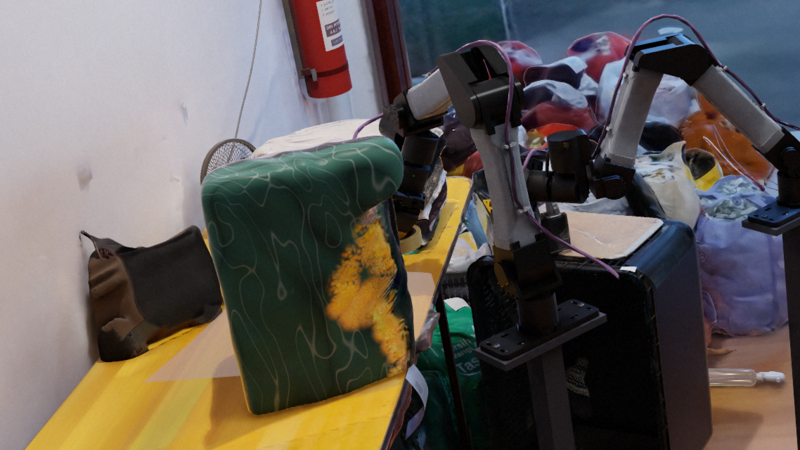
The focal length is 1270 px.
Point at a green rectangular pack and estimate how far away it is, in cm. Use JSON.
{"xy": [347, 287], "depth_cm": 186.9}
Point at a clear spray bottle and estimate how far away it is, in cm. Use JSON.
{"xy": [714, 377], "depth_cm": 315.6}
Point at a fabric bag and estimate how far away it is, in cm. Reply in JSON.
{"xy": [180, 266], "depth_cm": 223.6}
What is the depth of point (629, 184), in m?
2.241
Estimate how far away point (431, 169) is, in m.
2.484
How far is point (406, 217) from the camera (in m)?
2.197
